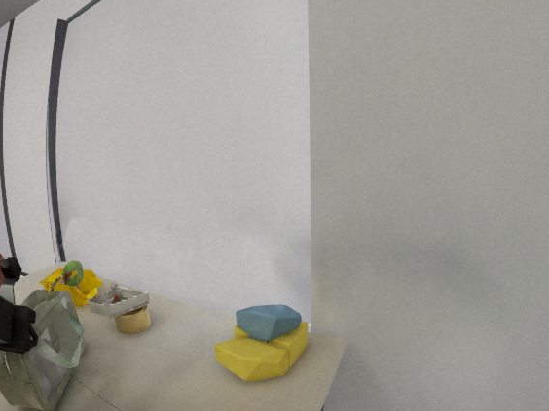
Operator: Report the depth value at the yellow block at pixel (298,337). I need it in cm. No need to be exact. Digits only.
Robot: 58
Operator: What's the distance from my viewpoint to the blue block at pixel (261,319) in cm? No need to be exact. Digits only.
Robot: 55
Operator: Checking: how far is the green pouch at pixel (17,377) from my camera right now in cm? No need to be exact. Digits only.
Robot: 32
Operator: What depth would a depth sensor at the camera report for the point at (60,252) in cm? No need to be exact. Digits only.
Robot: 144
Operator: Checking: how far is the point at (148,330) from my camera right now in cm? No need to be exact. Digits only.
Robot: 68
